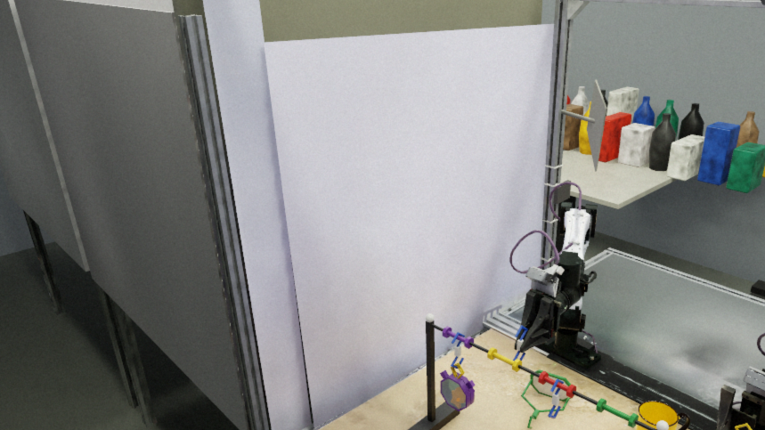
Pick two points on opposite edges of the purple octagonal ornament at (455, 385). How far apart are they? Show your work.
Real span ≈ 8.1 cm
Edge pixels: (449, 374), (468, 406)
Span in the image = √((468 − 449)² + (406 − 374)²) = 37 px
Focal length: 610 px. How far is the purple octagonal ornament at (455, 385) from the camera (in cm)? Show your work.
Depth = focal length × real span / span in the image = 610 × 8.1 / 37 = 133.5 cm
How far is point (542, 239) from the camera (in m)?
2.04
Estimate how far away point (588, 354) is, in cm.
172.6
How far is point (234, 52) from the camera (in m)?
1.14
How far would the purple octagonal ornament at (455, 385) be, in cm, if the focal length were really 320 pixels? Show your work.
Depth = focal length × real span / span in the image = 320 × 8.1 / 37 = 70.1 cm
